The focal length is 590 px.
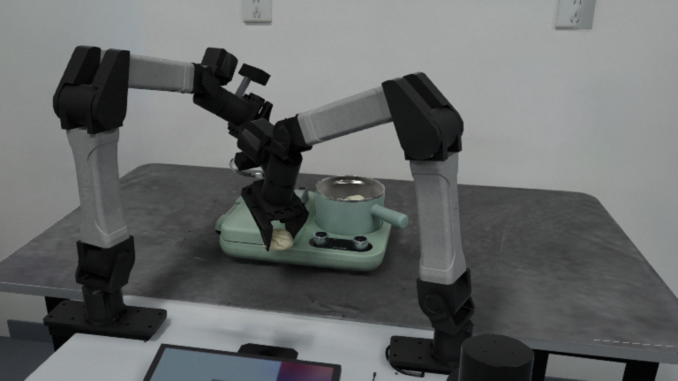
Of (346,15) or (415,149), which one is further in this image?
(346,15)

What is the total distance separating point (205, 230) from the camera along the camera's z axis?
1433 millimetres

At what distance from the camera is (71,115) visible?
35.58 inches

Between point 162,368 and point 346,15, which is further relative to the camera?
point 346,15

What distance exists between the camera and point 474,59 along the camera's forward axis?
1652 millimetres

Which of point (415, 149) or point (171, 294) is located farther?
point (171, 294)

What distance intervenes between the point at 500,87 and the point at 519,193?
12.23 inches

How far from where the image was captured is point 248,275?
1234 mm

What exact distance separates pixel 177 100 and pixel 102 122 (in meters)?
0.953

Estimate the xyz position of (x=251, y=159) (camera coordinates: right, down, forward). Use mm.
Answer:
(-166, -59, 1114)

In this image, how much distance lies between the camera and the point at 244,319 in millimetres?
1080

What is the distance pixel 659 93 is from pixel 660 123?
83mm

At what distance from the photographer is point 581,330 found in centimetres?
107.6

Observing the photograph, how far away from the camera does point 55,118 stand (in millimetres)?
1899

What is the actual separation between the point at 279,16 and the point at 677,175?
4.019 feet

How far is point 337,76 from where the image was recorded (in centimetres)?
172.3

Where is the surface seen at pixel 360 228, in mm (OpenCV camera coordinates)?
(47, 84, 1292)
